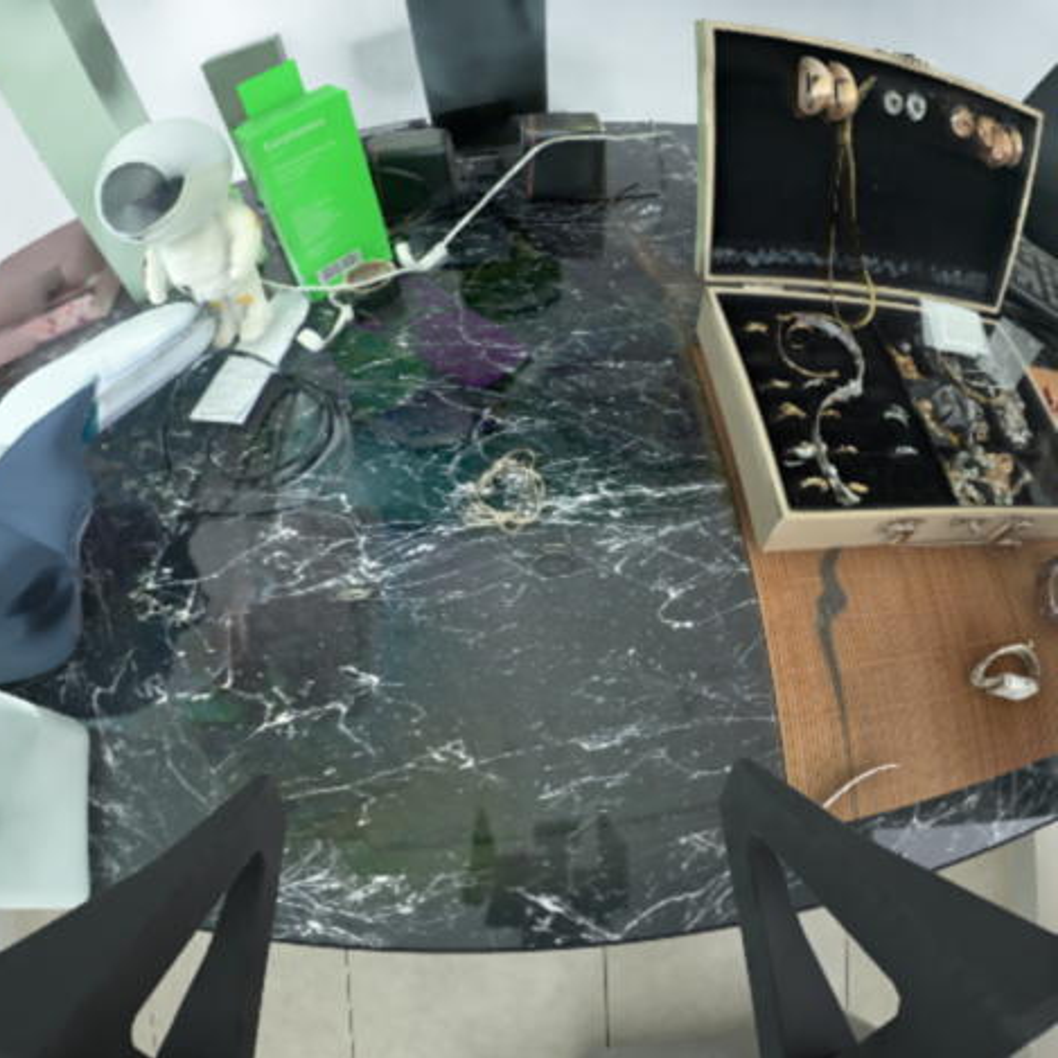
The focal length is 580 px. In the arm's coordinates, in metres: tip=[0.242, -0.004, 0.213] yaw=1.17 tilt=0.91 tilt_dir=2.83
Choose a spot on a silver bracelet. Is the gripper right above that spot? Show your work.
Silver bracelet: at (840, 393)
Going straight down, the gripper lands at: (532, 808)
Error right in the picture ~ 0.198 m
Error up in the picture ~ 0.213 m
Picture right, in the arm's axes = (cos(yaw), sin(yaw)) = (cos(1.17), sin(1.17)) = (0.390, 0.921)
Picture up, in the arm's axes = (-sin(yaw), cos(yaw)) = (-0.921, 0.390)
Move = error right * picture right + error up * picture up = 0.198 * (0.390, 0.921) + 0.213 * (-0.921, 0.390) = (-0.119, 0.265) m
New position = tip + move = (0.242, -0.004) + (-0.119, 0.265) = (0.123, 0.261) m
Length of the move = sqrt((-0.119)**2 + 0.265**2) = 0.290 m
Lined up (within 0.02 m)? 0.290 >= 0.02, so no
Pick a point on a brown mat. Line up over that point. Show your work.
Brown mat: at (842, 691)
Going straight down, the gripper lands at: (532, 808)
Error right in the picture ~ 0.168 m
Error up in the picture ~ 0.045 m
Picture right, in the arm's axes = (cos(yaw), sin(yaw)) = (cos(1.17), sin(1.17)) = (0.390, 0.921)
Picture up, in the arm's axes = (-sin(yaw), cos(yaw)) = (-0.921, 0.390)
Move = error right * picture right + error up * picture up = 0.168 * (0.390, 0.921) + 0.045 * (-0.921, 0.390) = (0.024, 0.172) m
New position = tip + move = (0.242, -0.004) + (0.024, 0.172) = (0.266, 0.168) m
Length of the move = sqrt(0.024**2 + 0.172**2) = 0.174 m
Lined up before moving (within 0.02 m)? 0.174 >= 0.02, so no
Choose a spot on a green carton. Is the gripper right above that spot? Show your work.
Green carton: at (344, 213)
Going straight down, the gripper lands at: (532, 808)
Error right in the picture ~ -0.120 m
Error up in the picture ~ 0.400 m
Picture right, in the arm's axes = (cos(yaw), sin(yaw)) = (cos(1.17), sin(1.17)) = (0.390, 0.921)
Picture up, in the arm's axes = (-sin(yaw), cos(yaw)) = (-0.921, 0.390)
Move = error right * picture right + error up * picture up = -0.120 * (0.390, 0.921) + 0.400 * (-0.921, 0.390) = (-0.415, 0.045) m
New position = tip + move = (0.242, -0.004) + (-0.415, 0.045) = (-0.173, 0.041) m
Length of the move = sqrt((-0.415)**2 + 0.045**2) = 0.417 m
Lined up (within 0.02 m)? 0.417 >= 0.02, so no
